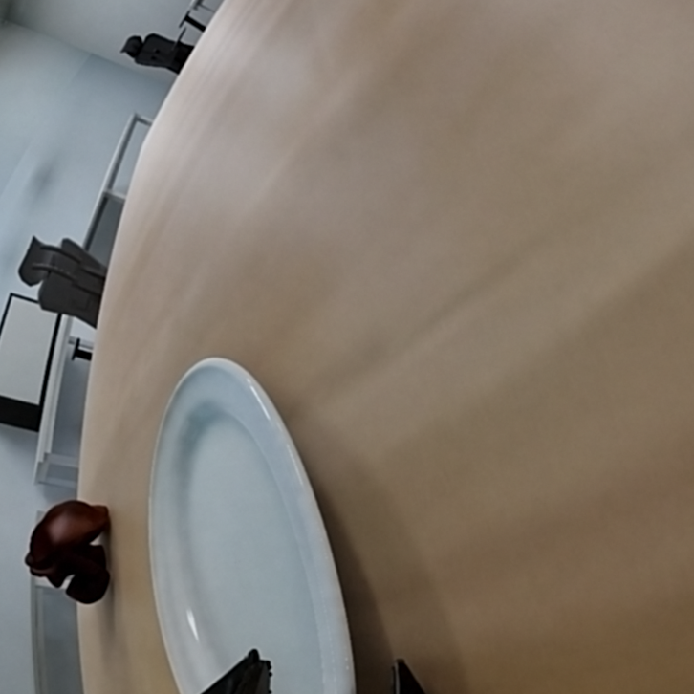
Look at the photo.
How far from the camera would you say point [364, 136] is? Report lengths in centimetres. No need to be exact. The camera is 16 centimetres from point [364, 136].
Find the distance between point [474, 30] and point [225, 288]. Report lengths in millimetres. approx 166 millimetres
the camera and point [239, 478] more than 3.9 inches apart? yes
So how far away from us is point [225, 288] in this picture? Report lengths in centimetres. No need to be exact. Roughly 24 centimetres.
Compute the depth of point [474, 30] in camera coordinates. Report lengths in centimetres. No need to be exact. Depth: 13 centimetres.
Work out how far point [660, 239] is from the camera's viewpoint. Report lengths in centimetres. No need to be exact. About 7 centimetres from the camera.
